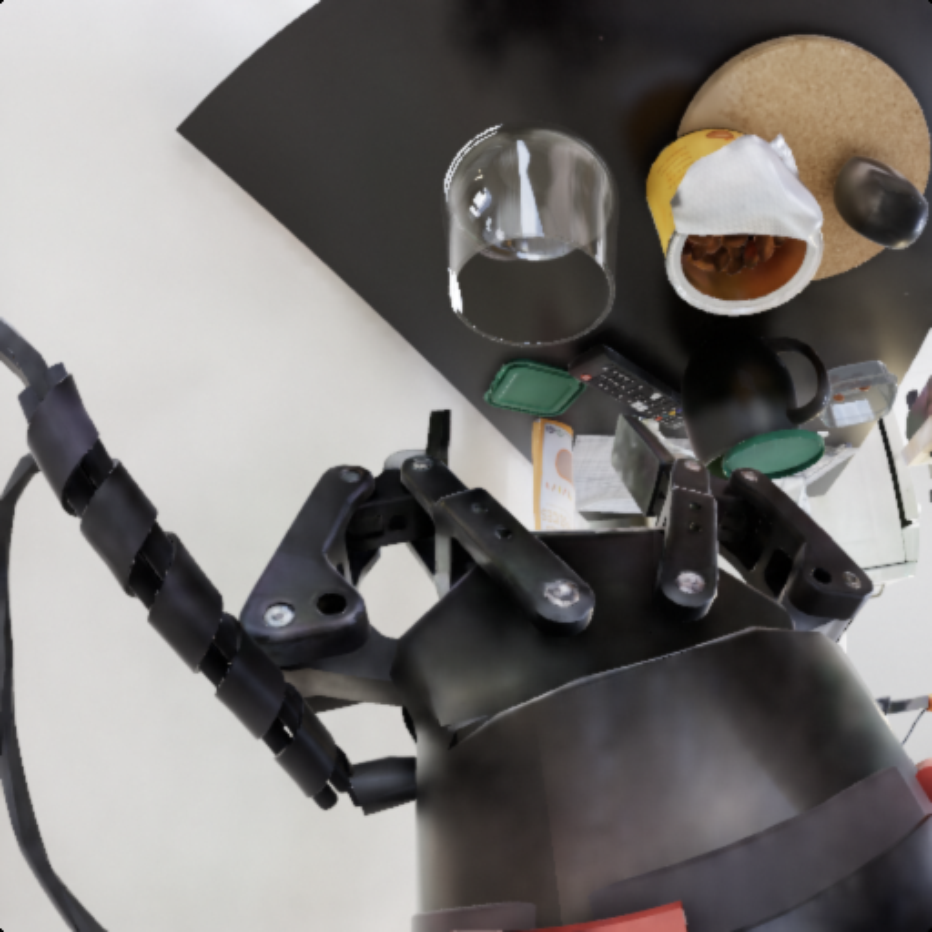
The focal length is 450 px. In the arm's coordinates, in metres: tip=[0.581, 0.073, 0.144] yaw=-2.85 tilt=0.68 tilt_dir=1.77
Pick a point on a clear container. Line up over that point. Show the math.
Clear container: pixel (506, 193)
Going straight down, the gripper lands at: (528, 191)
Gap right in the picture: about -0.017 m
Gap up in the picture: about 0.049 m
Picture right, in the arm's axes = (cos(yaw), sin(yaw)) = (cos(-2.85), sin(-2.85)) = (-0.958, -0.287)
Picture up, in the arm's axes = (-sin(yaw), cos(yaw)) = (0.287, -0.958)
Move = gap right * picture right + gap up * picture up = -0.017 * (-0.958, -0.287) + 0.049 * (0.287, -0.958) = (0.030, -0.042) m
Goal = tip + move = (0.581, 0.073) + (0.030, -0.042) = (0.611, 0.031) m
Distance to move = sqrt(0.030^2 + (-0.042)^2) = 0.052 m
Lined up to begin with (within 0.02 m)? 0.052 >= 0.02, so no
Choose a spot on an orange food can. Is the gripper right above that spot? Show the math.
Orange food can: pixel (690, 195)
Going straight down, the gripper lands at: (528, 191)
Gap right in the picture: about 0.062 m
Gap up in the picture: about 0.057 m
Picture right, in the arm's axes = (cos(yaw), sin(yaw)) = (cos(-2.85), sin(-2.85)) = (-0.958, -0.287)
Picture up, in the arm's axes = (-sin(yaw), cos(yaw)) = (0.287, -0.958)
Move = gap right * picture right + gap up * picture up = 0.062 * (-0.958, -0.287) + 0.057 * (0.287, -0.958) = (-0.043, -0.072) m
Goal = tip + move = (0.581, 0.073) + (-0.043, -0.072) = (0.538, 0.001) m
Distance to move = sqrt((-0.043)^2 + (-0.072)^2) = 0.084 m
Lined up (within 0.02 m)? 0.084 >= 0.02, so no
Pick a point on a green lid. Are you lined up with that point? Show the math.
Green lid: pixel (547, 384)
Going straight down, the gripper lands at: (528, 191)
Gap right in the picture: about 0.051 m
Gap up in the picture: about -0.215 m
Picture right, in the arm's axes = (cos(yaw), sin(yaw)) = (cos(-2.85), sin(-2.85)) = (-0.958, -0.287)
Picture up, in the arm's axes = (-sin(yaw), cos(yaw)) = (0.287, -0.958)
Move = gap right * picture right + gap up * picture up = 0.051 * (-0.958, -0.287) + (-0.215) * (0.287, -0.958) = (-0.111, 0.191) m
Goal = tip + move = (0.581, 0.073) + (-0.111, 0.191) = (0.470, 0.264) m
Distance to move = sqrt((-0.111)^2 + 0.191^2) = 0.221 m
Lined up (within 0.02 m)? 0.221 >= 0.02, so no
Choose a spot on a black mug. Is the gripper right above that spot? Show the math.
Black mug: pixel (736, 397)
Going straight down, the gripper lands at: (528, 191)
Gap right in the picture: about 0.175 m
Gap up in the picture: about -0.093 m
Picture right, in the arm's axes = (cos(yaw), sin(yaw)) = (cos(-2.85), sin(-2.85)) = (-0.958, -0.287)
Picture up, in the arm's axes = (-sin(yaw), cos(yaw)) = (0.287, -0.958)
Move = gap right * picture right + gap up * picture up = 0.175 * (-0.958, -0.287) + (-0.093) * (0.287, -0.958) = (-0.194, 0.039) m
Goal = tip + move = (0.581, 0.073) + (-0.194, 0.039) = (0.387, 0.112) m
Distance to move = sqrt((-0.194)^2 + 0.039^2) = 0.198 m
Lined up (within 0.02 m)? 0.198 >= 0.02, so no
